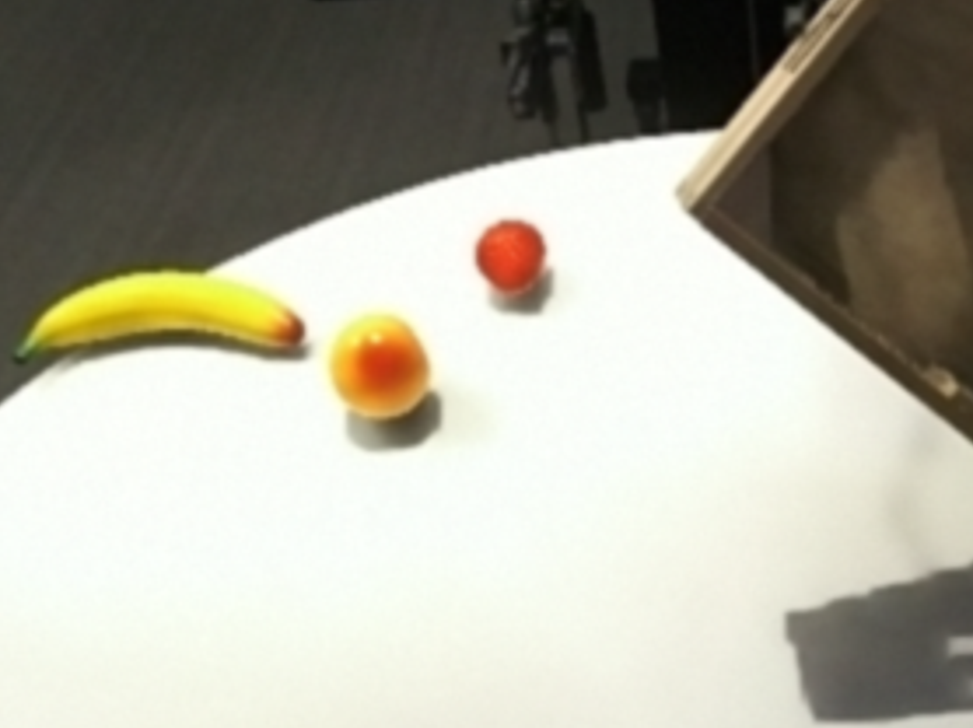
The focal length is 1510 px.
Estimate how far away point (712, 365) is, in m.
0.870
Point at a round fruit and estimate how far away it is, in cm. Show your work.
Position in the image: (390, 376)
Edge pixels: (329, 365), (429, 365)
Size in pixels = 429 − 329 = 100 px
Actual size ≈ 5.5 cm
Distance = focal length × actual size ÷ size in pixels = 1510 × 5.5 ÷ 100 = 83.0 cm
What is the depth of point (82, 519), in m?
0.849
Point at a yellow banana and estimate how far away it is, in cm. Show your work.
Position in the image: (127, 302)
Edge pixels: (42, 321), (286, 305)
Size in pixels = √((286 − 42)² + (321 − 305)²) = 245 px
Actual size ≈ 15.9 cm
Distance = focal length × actual size ÷ size in pixels = 1510 × 15.9 ÷ 245 = 98.0 cm
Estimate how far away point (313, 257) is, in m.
1.007
